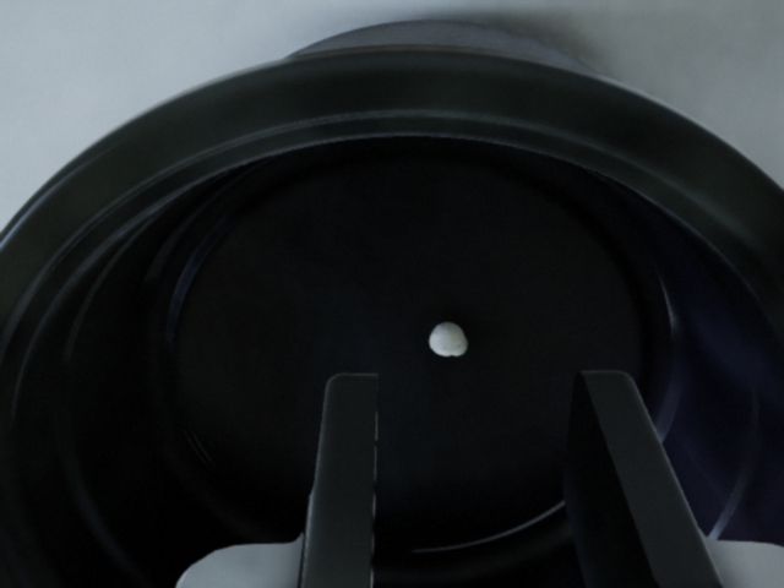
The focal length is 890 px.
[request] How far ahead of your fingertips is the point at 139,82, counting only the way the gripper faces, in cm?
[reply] 13.7
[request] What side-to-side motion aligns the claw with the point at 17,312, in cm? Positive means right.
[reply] -7.5
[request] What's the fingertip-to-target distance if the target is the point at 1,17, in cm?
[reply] 17.8
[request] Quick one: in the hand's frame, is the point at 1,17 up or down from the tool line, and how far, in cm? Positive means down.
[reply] -2.1
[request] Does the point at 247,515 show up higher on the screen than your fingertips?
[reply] No
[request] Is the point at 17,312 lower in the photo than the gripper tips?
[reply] No
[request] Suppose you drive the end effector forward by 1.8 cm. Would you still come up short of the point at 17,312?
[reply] Yes
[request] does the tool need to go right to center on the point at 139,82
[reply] No
